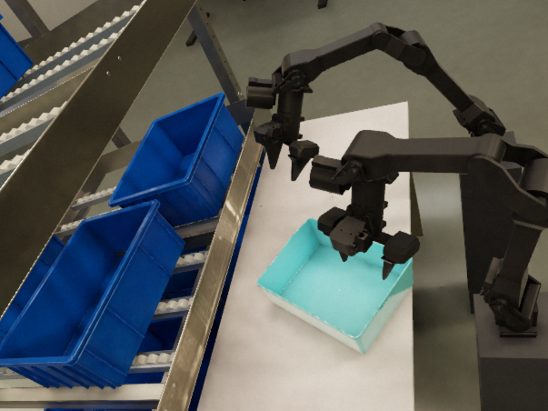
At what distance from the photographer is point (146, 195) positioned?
47.27 inches

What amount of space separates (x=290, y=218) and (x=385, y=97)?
1635mm

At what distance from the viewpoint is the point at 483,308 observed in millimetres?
905

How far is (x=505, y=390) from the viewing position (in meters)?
0.930

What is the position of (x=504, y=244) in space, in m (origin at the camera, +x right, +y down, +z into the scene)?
(0.677, 0.114, 1.318)

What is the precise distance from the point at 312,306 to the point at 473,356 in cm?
76.9

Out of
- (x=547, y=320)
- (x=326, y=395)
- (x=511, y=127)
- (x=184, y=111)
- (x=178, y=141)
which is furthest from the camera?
(x=511, y=127)

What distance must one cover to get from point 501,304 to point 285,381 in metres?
0.486

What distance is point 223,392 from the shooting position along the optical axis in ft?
3.377

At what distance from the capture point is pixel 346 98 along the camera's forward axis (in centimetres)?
283.7

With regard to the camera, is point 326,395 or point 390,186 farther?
point 390,186

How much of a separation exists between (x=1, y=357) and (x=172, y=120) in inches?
32.93

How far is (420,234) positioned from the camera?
1926 millimetres

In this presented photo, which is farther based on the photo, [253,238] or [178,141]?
[178,141]

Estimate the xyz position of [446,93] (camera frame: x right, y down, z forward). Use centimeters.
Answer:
(39.0, -25.3, 103.1)

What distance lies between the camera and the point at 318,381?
3.178ft

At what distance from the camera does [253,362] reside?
3.466 feet

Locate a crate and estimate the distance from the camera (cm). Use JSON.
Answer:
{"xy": [194, 140], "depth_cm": 152.6}
